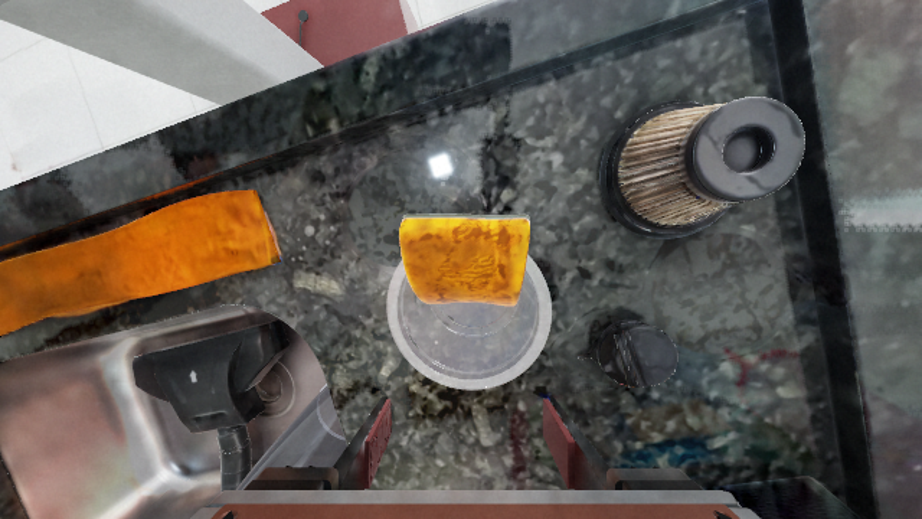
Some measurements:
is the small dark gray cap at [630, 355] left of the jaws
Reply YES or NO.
NO

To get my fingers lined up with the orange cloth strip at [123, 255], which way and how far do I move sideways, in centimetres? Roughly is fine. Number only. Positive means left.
32

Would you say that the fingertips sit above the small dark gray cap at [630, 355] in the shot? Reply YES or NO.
NO

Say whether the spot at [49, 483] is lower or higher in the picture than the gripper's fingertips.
lower

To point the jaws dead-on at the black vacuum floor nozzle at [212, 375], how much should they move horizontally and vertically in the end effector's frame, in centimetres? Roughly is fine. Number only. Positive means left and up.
(35, -7)

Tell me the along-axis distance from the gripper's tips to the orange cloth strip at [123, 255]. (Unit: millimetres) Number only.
118

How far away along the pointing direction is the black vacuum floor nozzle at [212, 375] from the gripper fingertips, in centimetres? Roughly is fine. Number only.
26

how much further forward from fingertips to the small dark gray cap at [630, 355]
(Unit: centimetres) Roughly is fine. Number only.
5

